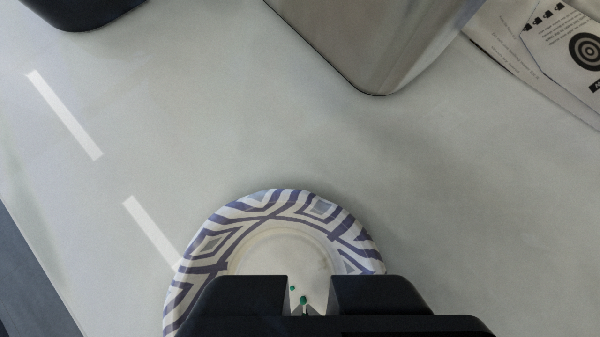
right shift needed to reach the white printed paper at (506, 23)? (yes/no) yes
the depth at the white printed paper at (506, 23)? 0.218 metres
